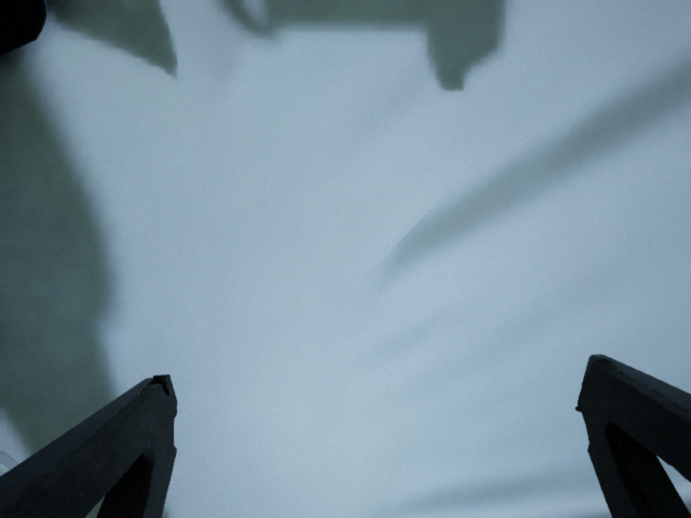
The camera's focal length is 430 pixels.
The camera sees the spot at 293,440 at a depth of 0.227 m.
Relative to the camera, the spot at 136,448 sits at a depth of 0.080 m.
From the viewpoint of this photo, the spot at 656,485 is 0.080 m away.
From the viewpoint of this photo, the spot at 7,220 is 0.190 m away.
